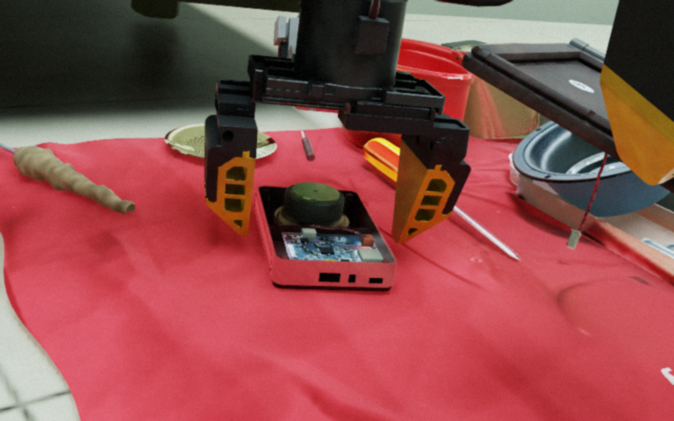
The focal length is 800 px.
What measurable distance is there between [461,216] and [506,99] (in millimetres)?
239

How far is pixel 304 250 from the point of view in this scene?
454 millimetres

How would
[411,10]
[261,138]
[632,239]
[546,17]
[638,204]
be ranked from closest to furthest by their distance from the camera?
[632,239], [638,204], [261,138], [411,10], [546,17]

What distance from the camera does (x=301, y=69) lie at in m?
0.429

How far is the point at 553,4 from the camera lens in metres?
1.711

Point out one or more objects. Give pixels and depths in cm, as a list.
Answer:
- open red housing (346, 263): 42.7 cm
- lumpy beige rod (50, 167): 50.8 cm

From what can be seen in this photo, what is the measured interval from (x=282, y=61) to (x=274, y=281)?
128 millimetres

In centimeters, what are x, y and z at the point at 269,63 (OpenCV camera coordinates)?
(-3.8, -8.4, 45.6)

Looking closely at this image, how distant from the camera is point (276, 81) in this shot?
412mm

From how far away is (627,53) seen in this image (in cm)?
21.5

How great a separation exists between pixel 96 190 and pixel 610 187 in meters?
0.340

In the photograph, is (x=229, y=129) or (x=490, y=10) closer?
(x=229, y=129)

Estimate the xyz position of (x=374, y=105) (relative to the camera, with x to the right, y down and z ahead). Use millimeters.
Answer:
(20, -55, 421)

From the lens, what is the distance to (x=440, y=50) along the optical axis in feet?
2.574

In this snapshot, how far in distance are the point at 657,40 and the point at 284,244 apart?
284 mm

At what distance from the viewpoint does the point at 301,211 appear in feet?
1.588

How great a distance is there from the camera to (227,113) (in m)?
0.432

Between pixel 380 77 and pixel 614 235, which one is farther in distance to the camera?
pixel 614 235
